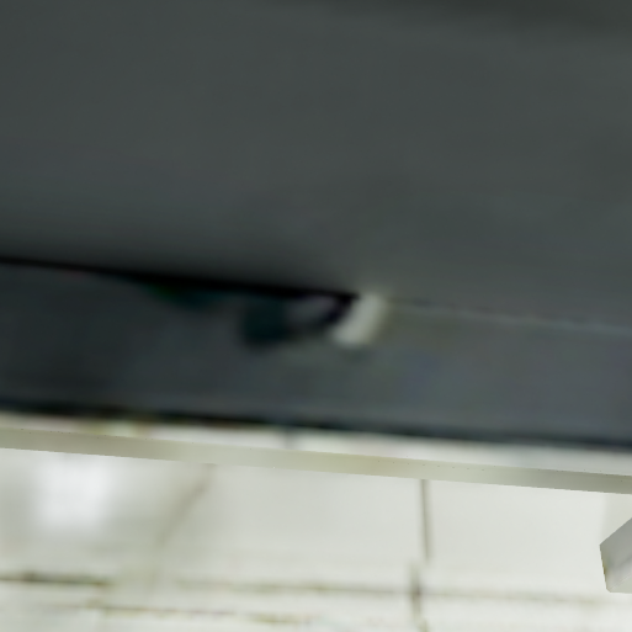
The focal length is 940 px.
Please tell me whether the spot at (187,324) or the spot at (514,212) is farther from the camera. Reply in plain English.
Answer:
Comparing how far the spot at (187,324) and the spot at (514,212) are from the camera, the farther is the spot at (514,212).
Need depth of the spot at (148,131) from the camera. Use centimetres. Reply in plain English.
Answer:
The spot at (148,131) is at a depth of 73.9 centimetres.
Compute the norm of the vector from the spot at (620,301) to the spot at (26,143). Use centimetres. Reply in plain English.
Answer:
As the crow flies, the spot at (620,301) to the spot at (26,143) is 47.1 centimetres.
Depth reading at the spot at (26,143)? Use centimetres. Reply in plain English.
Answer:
The spot at (26,143) is at a depth of 71.2 centimetres.
